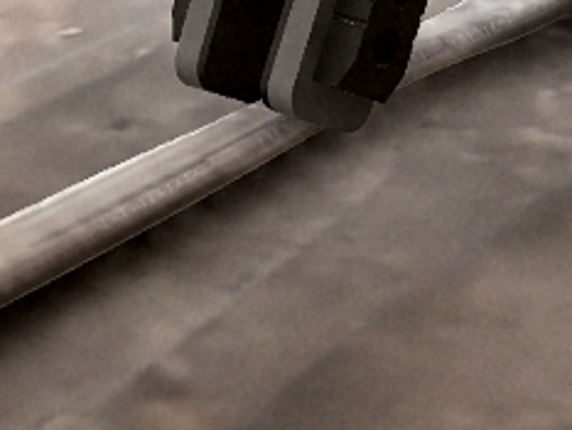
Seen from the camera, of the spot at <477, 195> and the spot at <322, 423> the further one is the spot at <477, 195>.
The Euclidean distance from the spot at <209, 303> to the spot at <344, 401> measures 1.3 in.
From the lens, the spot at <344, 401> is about 9.8 in away.
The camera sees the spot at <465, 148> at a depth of 12.5 in.
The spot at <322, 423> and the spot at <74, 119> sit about 4.3 in from each other.
